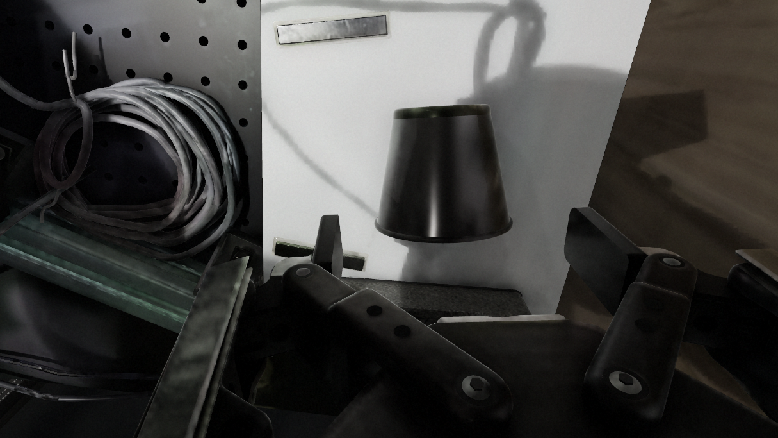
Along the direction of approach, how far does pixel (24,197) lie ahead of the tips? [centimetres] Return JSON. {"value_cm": 12.3}
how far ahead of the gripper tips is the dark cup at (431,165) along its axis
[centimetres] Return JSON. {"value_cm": 2.4}
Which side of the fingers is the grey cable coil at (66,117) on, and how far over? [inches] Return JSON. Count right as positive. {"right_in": -9.1}
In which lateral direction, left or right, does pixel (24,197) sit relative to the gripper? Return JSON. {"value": "left"}
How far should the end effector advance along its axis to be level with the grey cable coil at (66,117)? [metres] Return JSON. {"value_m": 0.112}
